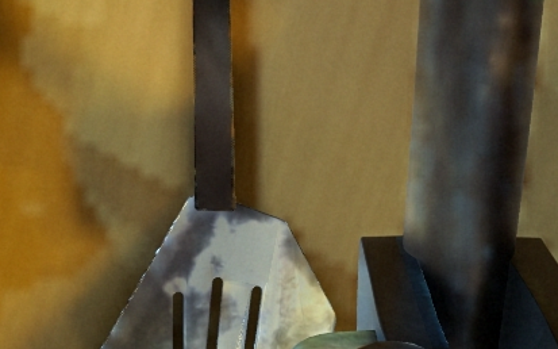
Q1. How far does the camera sit from the slotted spatula near (214, 230)? Use cm.
A1. about 27.6 centimeters

Q2. So how far away from us is the spot at pixel (95, 200) in this picture? Use cm.
A2. about 27.7 centimeters

Q3. Please compute the straight-line distance between the spot at pixel (19, 117) and the spot at pixel (95, 200). Use cm.
A3. about 2.7 centimeters

Q4. What is the depth separation between the spot at pixel (520, 294) and the spot at pixel (19, 117), the farther of the two? Use cm.
A4. about 11.7 centimeters

